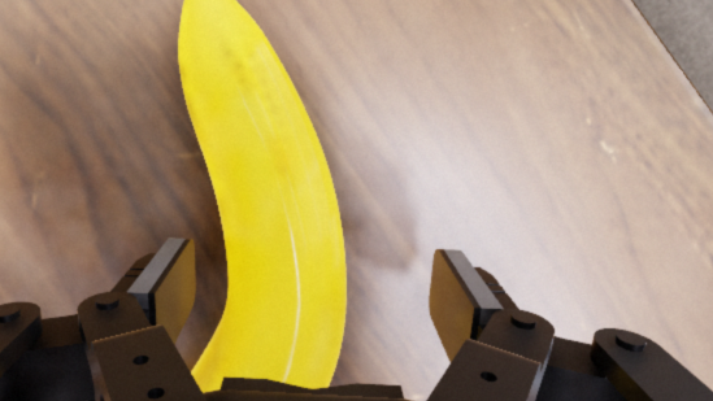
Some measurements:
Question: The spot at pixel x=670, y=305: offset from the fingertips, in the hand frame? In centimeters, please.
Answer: right 12.1 cm; down 1.8 cm; forward 1.6 cm

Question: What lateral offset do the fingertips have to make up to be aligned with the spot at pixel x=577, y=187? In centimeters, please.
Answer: right 8.9 cm

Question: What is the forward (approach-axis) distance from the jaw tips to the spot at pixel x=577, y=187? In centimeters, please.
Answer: 2.5 cm

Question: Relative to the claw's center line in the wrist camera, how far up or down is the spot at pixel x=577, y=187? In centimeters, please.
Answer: up 2.0 cm

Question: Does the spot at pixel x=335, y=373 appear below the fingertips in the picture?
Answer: yes

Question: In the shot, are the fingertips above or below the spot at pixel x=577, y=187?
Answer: below

